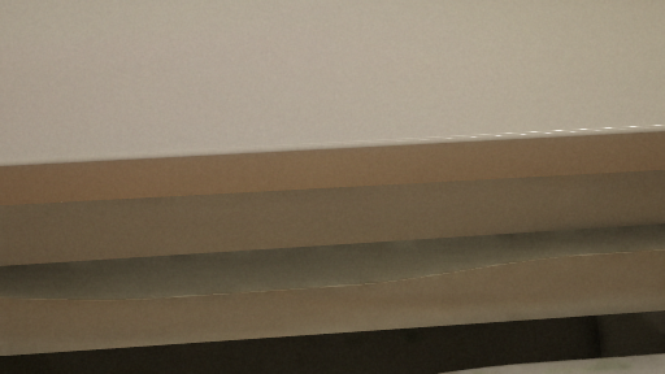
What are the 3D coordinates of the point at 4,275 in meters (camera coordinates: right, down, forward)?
(-0.092, 0.025, 0.498)

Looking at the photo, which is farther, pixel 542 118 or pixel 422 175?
pixel 422 175

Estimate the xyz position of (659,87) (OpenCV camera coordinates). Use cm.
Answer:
(6.4, -1.9, 34.8)

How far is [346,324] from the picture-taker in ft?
1.897

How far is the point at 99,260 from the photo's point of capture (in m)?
0.512

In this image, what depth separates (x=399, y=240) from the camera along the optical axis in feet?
1.696

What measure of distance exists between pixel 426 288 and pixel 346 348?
0.202m

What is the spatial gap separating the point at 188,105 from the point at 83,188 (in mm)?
32

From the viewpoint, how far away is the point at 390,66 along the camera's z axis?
1.136 feet

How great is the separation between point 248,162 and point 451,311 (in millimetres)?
232

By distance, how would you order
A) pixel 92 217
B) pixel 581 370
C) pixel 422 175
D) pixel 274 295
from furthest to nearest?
pixel 581 370, pixel 274 295, pixel 92 217, pixel 422 175

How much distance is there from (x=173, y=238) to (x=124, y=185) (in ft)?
0.375

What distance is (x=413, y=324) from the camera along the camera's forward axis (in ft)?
1.930

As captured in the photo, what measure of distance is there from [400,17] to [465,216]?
0.132m

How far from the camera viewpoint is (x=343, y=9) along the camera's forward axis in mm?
349

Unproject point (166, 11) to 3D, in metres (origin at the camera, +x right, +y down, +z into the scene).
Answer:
(-0.032, -0.034, 0.347)

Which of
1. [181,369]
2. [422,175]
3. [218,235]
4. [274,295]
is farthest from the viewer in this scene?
[181,369]

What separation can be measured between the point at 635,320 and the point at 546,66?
0.338 meters

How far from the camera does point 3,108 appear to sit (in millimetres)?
341

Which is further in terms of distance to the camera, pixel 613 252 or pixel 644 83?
pixel 613 252

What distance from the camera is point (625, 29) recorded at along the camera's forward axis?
35.0 centimetres

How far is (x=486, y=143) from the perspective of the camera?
1.136 ft

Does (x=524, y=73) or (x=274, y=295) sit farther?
(x=274, y=295)
